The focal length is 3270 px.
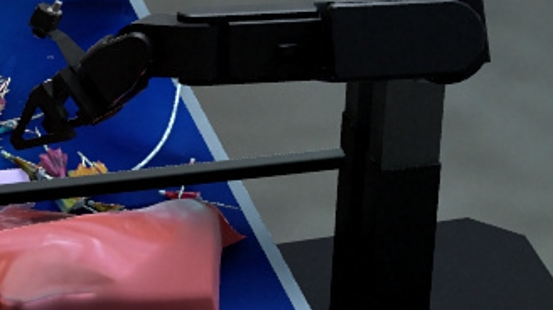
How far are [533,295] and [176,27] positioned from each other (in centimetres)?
109.9

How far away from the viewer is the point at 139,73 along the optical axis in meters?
3.459

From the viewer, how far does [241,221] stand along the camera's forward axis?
3608 mm

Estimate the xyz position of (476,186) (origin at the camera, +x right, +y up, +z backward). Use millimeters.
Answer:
(309, -48, -5069)

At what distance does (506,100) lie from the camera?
528.9 cm

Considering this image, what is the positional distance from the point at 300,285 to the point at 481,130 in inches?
35.31

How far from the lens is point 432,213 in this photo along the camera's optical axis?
4042 mm

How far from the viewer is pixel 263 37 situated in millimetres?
3451

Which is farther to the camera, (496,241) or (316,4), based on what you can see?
(496,241)

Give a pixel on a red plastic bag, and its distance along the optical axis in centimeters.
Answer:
(42, 273), 336.0 centimeters

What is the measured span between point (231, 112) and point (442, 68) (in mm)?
1784

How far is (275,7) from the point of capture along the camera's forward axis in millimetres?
3473

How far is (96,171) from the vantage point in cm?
365.5

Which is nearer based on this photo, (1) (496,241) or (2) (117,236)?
(2) (117,236)

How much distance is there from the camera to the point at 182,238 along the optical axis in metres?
3.464

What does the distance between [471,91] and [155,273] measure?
1956 millimetres

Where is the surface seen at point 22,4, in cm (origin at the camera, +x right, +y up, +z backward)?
(-31.0, 18.4, -399.2)
